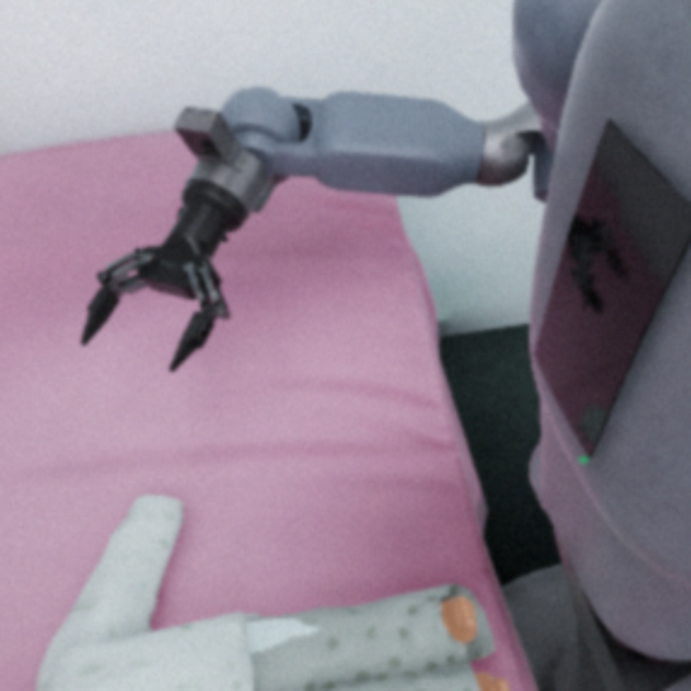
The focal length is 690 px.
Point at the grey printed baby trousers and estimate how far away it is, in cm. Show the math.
Position in the image: (395, 643)
Edge pixels: (253, 685), (475, 676)
Size in pixels = sqrt((475 - 253)^2 + (685 - 676)^2) = 222 px
Real size ≈ 18.4 cm
Distance from the camera = focal length * real size / size in pixels = 690 * 18.4 / 222 = 57.2 cm
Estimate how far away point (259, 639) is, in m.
0.602
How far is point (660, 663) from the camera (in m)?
0.513
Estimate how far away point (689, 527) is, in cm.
29.0
